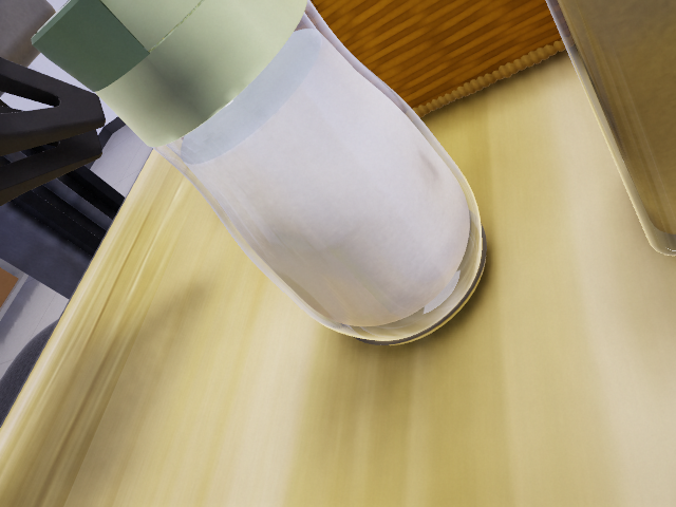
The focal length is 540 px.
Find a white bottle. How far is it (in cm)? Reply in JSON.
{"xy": [415, 229], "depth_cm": 12.7}
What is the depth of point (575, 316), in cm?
13.0
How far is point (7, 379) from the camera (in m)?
1.05
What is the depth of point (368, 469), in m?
0.14
